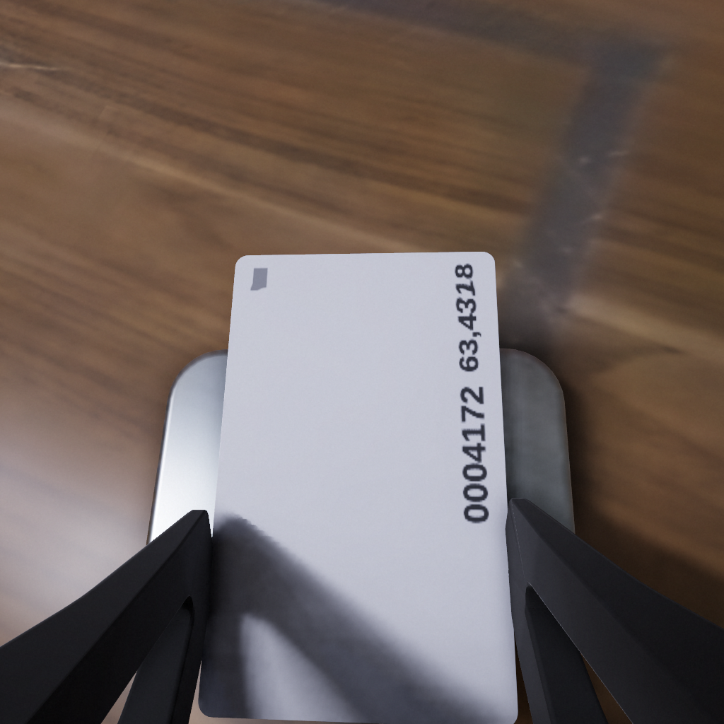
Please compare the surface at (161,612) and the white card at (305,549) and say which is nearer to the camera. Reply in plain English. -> Looking at the surface at (161,612) and the white card at (305,549), the camera sits closer to the surface at (161,612).
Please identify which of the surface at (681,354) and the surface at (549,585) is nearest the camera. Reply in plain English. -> Of the surface at (681,354) and the surface at (549,585), the one in front from the camera's view is the surface at (549,585).
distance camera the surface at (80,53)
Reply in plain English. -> The estimated depth of the surface at (80,53) from the camera is 22.2 cm.
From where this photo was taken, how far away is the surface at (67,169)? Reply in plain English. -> From where the picture was taken, the surface at (67,169) is about 20.5 cm away.
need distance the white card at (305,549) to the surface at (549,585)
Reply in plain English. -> Measured in 3D, the distance from the white card at (305,549) to the surface at (549,585) is 4.5 cm.
